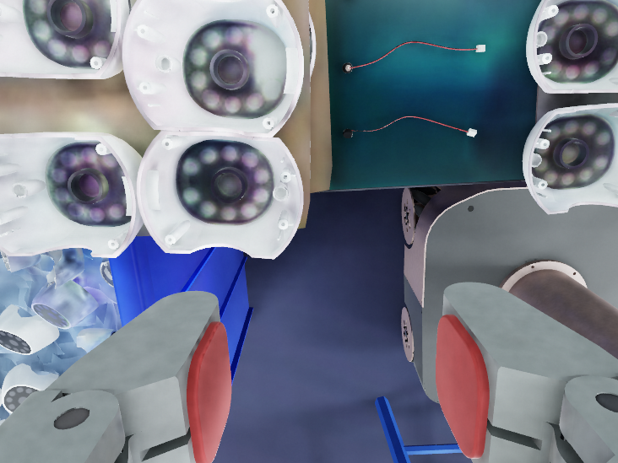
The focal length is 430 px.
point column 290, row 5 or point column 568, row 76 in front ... point column 290, row 5
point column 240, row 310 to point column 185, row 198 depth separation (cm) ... 80.9
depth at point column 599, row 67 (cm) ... 27.0
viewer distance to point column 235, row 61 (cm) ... 22.7
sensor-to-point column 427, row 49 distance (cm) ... 27.4
